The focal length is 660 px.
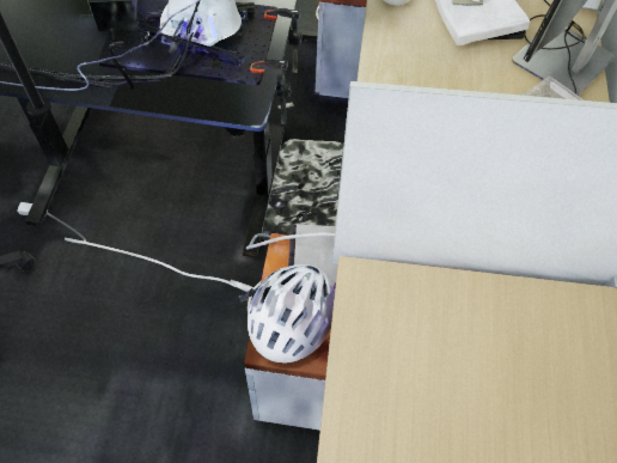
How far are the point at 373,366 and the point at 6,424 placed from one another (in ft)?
4.286

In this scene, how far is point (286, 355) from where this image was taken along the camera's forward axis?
159.4 cm

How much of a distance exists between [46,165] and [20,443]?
3.519 feet

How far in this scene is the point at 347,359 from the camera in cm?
147.3

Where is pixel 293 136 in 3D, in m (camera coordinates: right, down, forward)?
(-0.061, -0.389, 2.716)

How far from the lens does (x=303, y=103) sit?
110.61 inches

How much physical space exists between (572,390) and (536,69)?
0.975 m

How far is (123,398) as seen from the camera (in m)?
2.154

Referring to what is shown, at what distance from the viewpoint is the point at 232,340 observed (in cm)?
226.4

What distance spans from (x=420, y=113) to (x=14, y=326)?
1718 mm

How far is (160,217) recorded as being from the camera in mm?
2506

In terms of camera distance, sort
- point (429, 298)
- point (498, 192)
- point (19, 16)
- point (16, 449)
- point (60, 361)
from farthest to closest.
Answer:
point (60, 361), point (16, 449), point (19, 16), point (429, 298), point (498, 192)

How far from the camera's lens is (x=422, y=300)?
1.549 m

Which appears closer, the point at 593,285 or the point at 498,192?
the point at 498,192

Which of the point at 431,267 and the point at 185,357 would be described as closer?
the point at 431,267

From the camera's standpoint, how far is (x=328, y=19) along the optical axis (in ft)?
8.005

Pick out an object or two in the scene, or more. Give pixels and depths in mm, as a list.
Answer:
- white packet (462, 7): 2037 mm
- white helmet (280, 326): 1584 mm

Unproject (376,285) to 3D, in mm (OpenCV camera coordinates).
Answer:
(160, 127, 1567)
